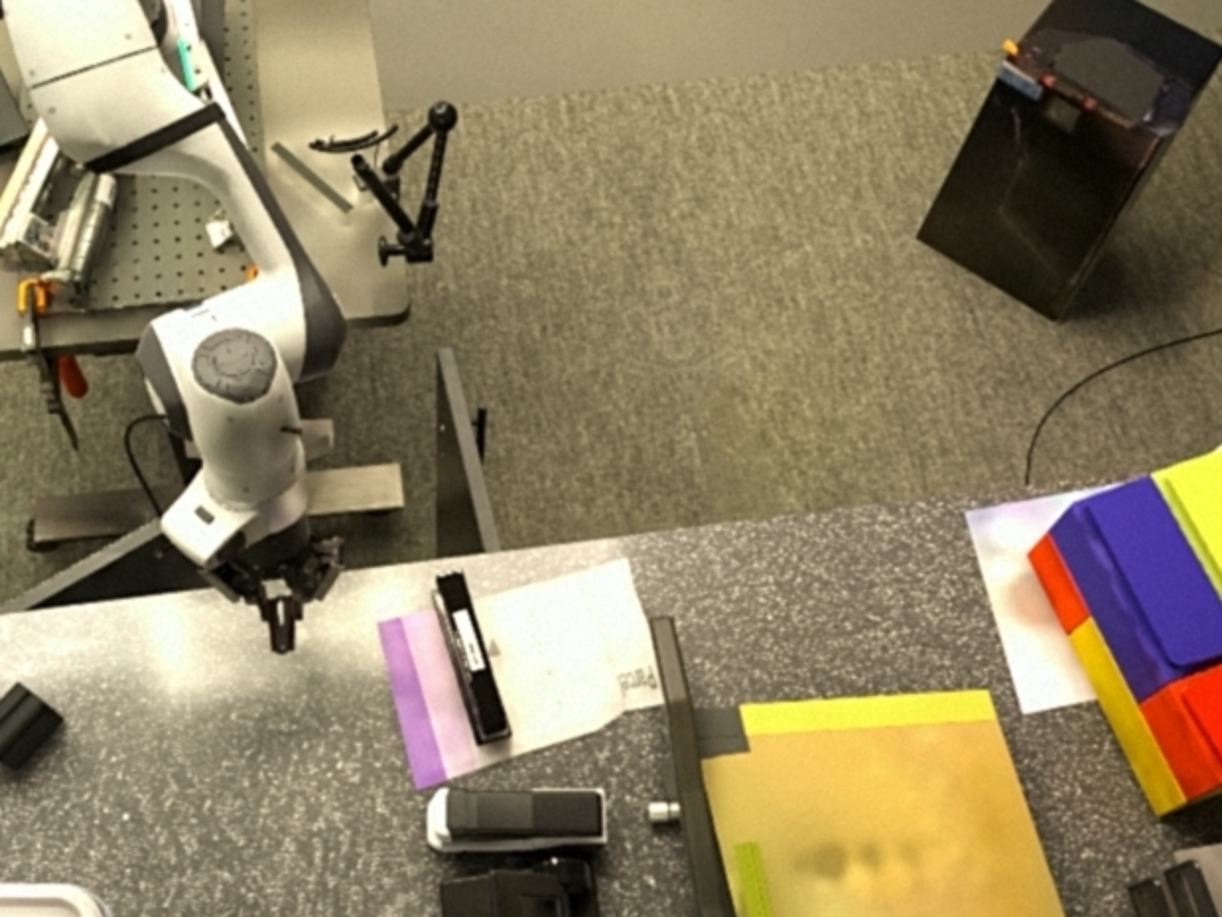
For the purple toy brick at 1167,643, the width is 0.11 meters.
The depth at the lime toy brick at 1195,486 is 1.38 meters.
From one end to the other, the purple toy brick at 1167,643 is roughly 0.19 meters.
